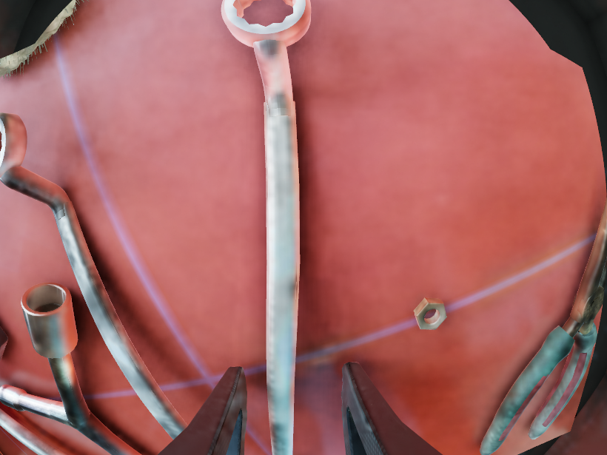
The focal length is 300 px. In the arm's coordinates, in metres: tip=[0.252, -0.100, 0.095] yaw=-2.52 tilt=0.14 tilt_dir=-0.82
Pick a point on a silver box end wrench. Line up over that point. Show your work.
Silver box end wrench: at (276, 95)
Spot straight below the gripper: (293, 369)
Gap right in the image: about -0.004 m
Gap up in the image: about 0.088 m
Image right, in the arm's axes = (cos(yaw), sin(yaw)) = (cos(-2.52), sin(-2.52)) = (-0.813, -0.582)
Image up, in the arm's axes = (-sin(yaw), cos(yaw)) = (0.582, -0.813)
Move = gap right * image right + gap up * image up = -0.004 * (-0.813, -0.582) + 0.088 * (0.582, -0.813) = (0.054, -0.069) m
New position = tip + move = (0.252, -0.100) + (0.054, -0.069) = (0.306, -0.169) m
Distance to move = sqrt(0.054^2 + (-0.069)^2) = 0.088 m
Already lined up (within 0.02 m)? 0.088 >= 0.02, so no
